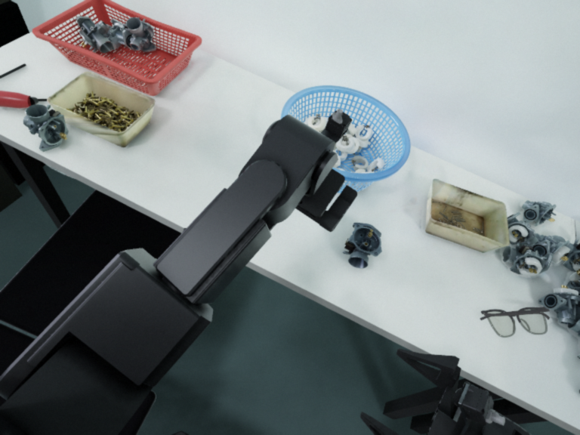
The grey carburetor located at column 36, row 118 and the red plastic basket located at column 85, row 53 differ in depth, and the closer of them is the grey carburetor.
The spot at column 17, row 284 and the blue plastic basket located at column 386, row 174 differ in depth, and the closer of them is the blue plastic basket located at column 386, row 174.
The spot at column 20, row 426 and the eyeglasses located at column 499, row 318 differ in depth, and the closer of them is the spot at column 20, row 426.
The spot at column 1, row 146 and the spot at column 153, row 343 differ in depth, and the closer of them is the spot at column 153, row 343.
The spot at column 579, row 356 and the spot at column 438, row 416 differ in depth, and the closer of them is the spot at column 438, row 416.
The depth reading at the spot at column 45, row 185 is 41 in.
